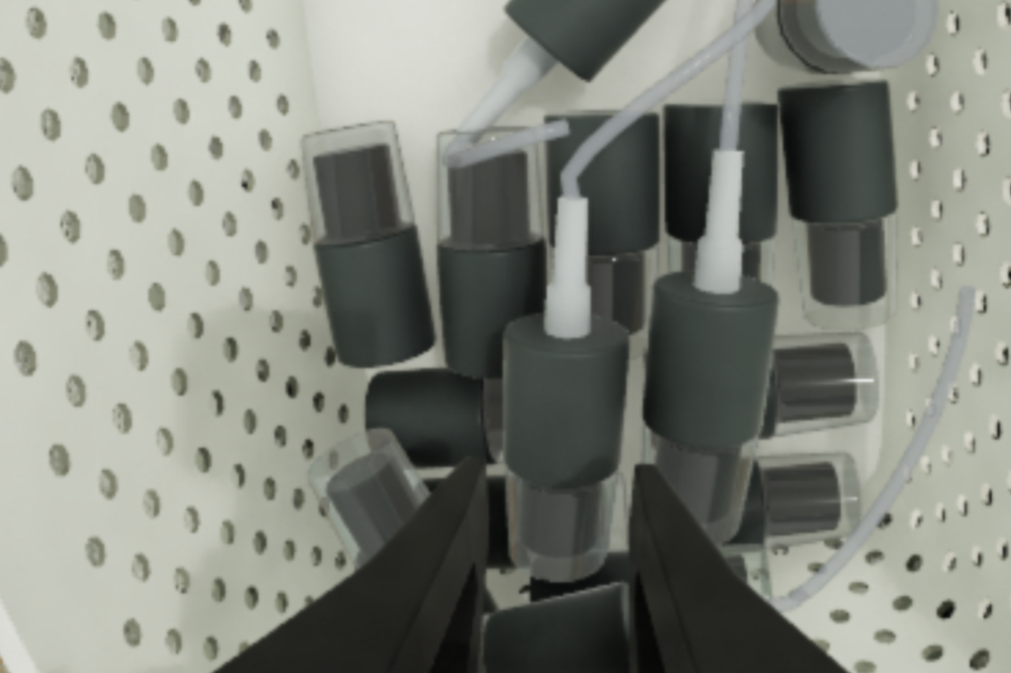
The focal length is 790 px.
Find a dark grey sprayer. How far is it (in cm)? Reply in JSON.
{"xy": [550, 468], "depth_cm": 12.2}
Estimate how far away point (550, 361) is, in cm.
11.6
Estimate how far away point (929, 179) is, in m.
0.129
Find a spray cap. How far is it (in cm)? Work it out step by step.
Location: (366, 166)
Edge pixels: (345, 126), (388, 364)
Apparent size = √((388 - 345)² + (364 - 126)²) = 242 px
Real size ≈ 4.3 cm
Depth = focal length · real size / apparent size = 790 · 4.3 / 242 = 14.0 cm
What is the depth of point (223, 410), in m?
0.123
